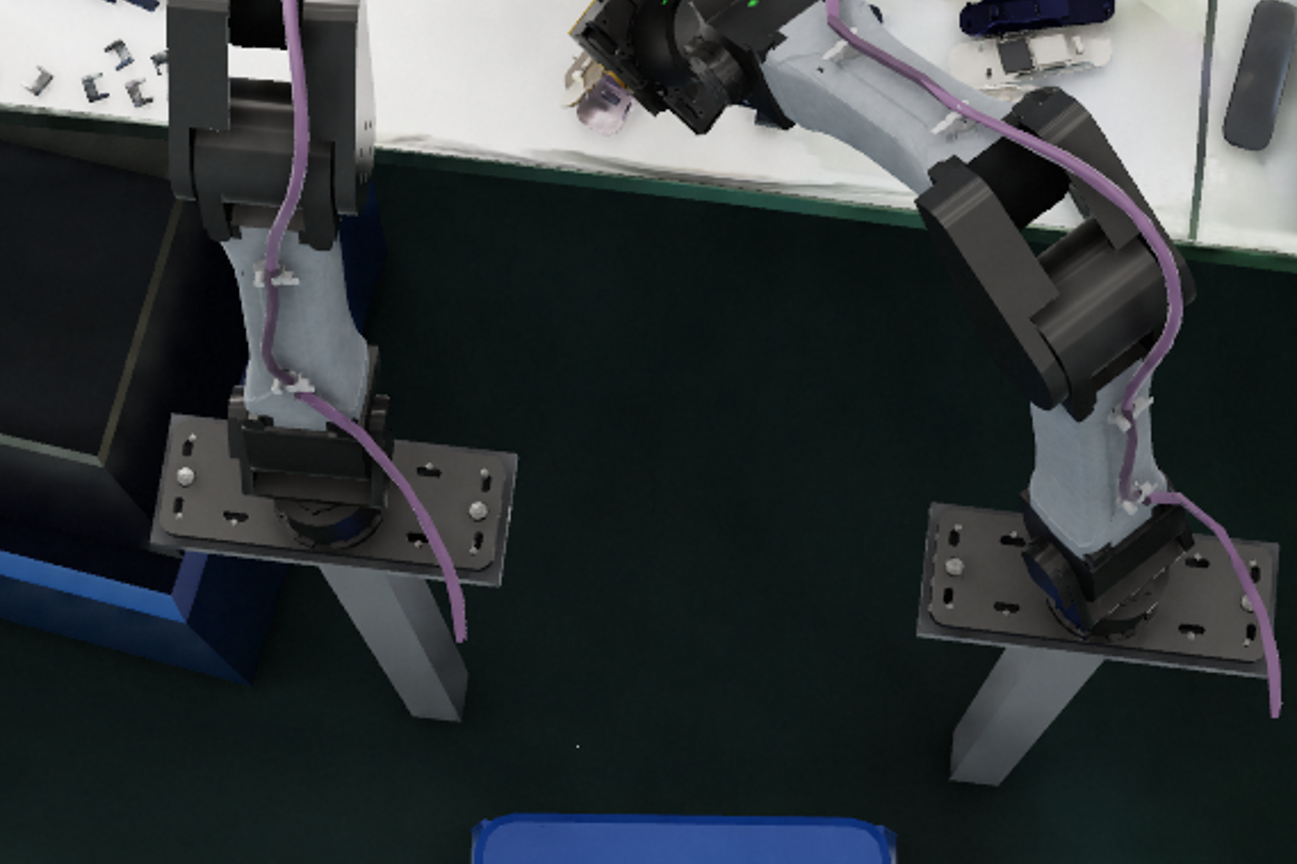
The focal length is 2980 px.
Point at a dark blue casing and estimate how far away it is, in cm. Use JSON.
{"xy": [1031, 10], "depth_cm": 187.5}
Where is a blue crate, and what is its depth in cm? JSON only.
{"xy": [92, 580], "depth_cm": 217.6}
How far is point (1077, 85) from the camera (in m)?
1.88
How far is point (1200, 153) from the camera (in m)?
1.86
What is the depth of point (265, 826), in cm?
252.6
